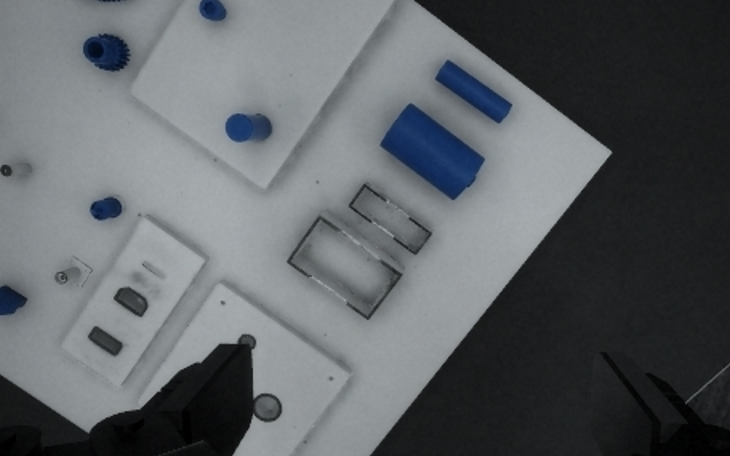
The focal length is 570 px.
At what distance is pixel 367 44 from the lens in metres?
0.36

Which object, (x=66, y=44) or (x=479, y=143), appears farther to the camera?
(x=66, y=44)

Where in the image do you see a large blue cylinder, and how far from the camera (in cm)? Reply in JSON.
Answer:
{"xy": [447, 165], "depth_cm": 33.9}

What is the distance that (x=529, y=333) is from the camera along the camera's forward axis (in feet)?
1.28

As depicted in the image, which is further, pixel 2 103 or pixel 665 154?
pixel 2 103

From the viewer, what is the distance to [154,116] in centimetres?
39.3

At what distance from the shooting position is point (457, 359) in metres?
0.40

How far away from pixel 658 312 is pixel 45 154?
0.43 meters

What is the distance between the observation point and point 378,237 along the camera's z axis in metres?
0.39

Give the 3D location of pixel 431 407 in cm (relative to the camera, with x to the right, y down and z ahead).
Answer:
(4.9, 12.9, 41.0)

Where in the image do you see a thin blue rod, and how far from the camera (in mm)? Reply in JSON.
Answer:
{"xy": [476, 90], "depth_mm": 347}

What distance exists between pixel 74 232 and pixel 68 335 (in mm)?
72

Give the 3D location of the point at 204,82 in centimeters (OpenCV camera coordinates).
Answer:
(-10.0, -9.1, 37.0)

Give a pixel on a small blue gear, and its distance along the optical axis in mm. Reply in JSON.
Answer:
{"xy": [96, 52], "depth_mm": 380}

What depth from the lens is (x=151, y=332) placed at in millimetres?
411

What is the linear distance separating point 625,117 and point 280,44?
0.22 m

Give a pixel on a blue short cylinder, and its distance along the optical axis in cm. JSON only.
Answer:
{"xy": [255, 125], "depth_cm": 33.9}

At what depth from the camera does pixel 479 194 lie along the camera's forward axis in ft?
1.22

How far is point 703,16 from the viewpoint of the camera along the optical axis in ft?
1.11

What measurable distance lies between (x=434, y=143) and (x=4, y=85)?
0.950 feet

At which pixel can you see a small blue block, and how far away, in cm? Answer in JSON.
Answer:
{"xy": [13, 301], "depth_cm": 41.6}
